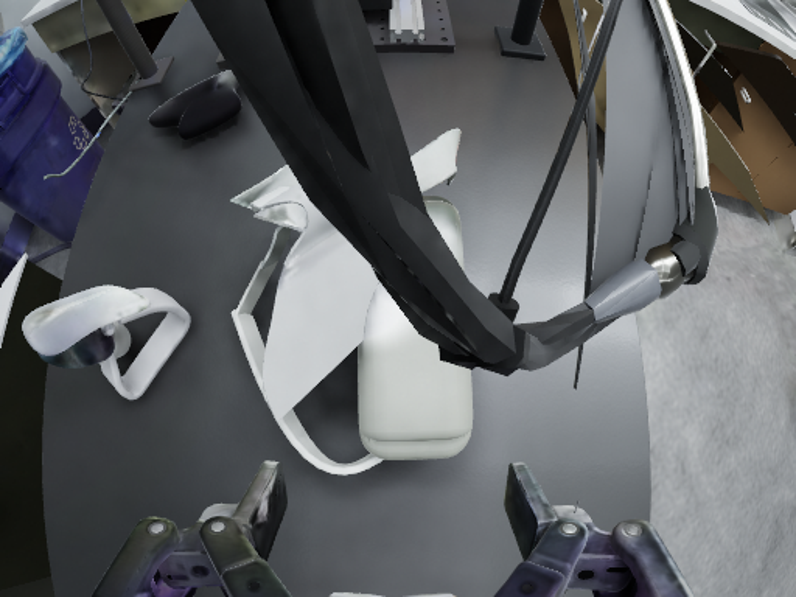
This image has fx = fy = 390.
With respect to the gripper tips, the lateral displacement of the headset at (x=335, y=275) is 3 cm to the left.
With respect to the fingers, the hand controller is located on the left.
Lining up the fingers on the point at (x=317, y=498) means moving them 6 cm to the left and 10 cm down.
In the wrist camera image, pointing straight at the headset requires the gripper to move up.
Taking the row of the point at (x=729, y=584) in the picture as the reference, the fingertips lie above it.
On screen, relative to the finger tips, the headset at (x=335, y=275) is higher.
